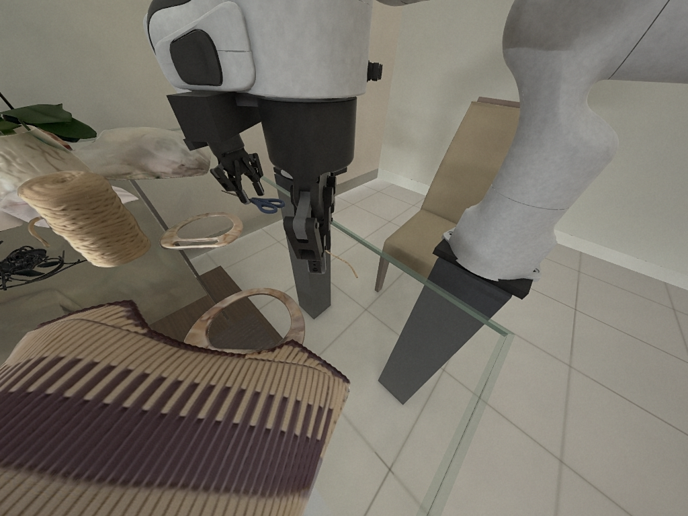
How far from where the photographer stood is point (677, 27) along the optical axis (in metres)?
0.176

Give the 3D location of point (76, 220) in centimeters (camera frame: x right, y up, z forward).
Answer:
(-41.3, 5.8, 31.6)

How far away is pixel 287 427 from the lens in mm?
161

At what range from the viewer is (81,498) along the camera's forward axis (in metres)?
0.110

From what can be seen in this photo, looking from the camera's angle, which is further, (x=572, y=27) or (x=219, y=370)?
(x=572, y=27)

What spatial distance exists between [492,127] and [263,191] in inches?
41.96

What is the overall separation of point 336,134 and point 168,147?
772 millimetres

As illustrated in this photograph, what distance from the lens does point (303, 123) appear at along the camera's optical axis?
135mm

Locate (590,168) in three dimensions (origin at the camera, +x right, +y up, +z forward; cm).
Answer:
(30.5, 11.1, 25.2)

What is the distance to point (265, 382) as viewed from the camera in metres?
0.182

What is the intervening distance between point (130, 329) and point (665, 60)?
566 mm

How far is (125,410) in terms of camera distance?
0.141 m

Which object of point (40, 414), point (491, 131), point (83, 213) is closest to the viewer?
point (40, 414)

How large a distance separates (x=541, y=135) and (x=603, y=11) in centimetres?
10.1

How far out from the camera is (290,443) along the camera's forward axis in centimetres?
15.7

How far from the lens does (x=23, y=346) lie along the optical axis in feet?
0.598

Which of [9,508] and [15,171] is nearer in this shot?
[9,508]

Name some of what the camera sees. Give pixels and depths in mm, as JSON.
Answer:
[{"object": "marbled ring handle", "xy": [164, 241], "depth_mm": 432}, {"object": "scissors", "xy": [265, 201], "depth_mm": 560}]
